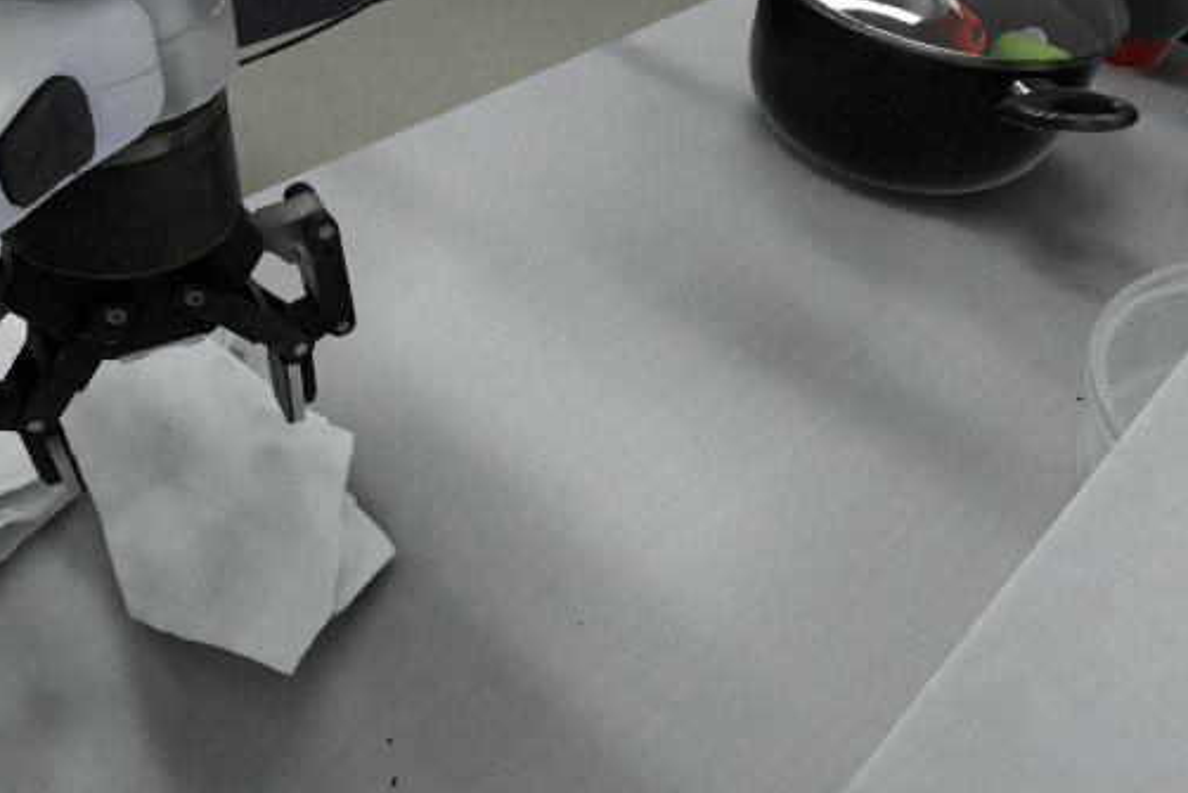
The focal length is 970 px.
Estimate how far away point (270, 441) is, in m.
0.42
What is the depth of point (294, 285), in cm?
56.2
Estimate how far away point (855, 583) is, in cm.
46.3
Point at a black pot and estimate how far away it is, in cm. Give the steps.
Position in the image: (886, 95)
Opposite edges: (749, 42), (1055, 142)
Apparent size = √((1055 − 749)² + (142 − 42)²) = 322 px
Physical size ≈ 22.1 cm
Depth = focal length × physical size ÷ apparent size = 970 × 22.1 ÷ 322 = 66.6 cm
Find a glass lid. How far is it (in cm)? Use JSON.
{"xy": [1014, 22], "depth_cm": 61.1}
